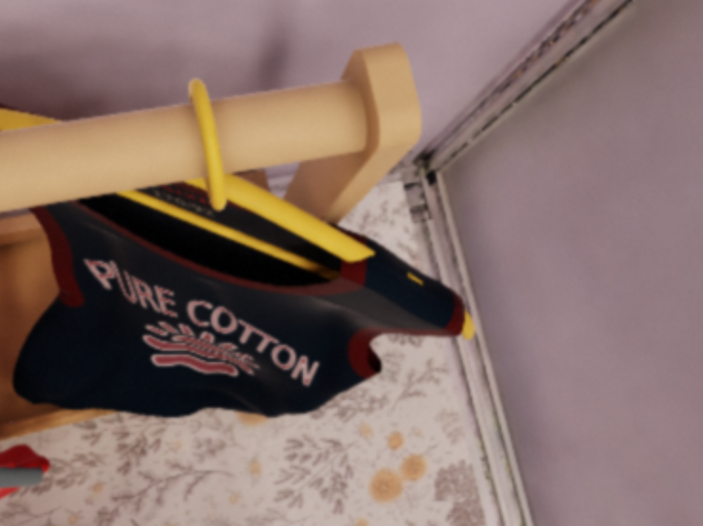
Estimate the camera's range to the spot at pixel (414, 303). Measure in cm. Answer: 38.5
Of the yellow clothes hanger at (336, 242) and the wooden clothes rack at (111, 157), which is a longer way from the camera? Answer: yellow clothes hanger
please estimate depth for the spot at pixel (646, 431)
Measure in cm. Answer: 64.1
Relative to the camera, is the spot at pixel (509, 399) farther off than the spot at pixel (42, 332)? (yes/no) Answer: yes
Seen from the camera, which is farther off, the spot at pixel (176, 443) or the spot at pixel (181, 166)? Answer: spot at pixel (176, 443)
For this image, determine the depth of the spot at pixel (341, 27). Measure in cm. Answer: 51.3
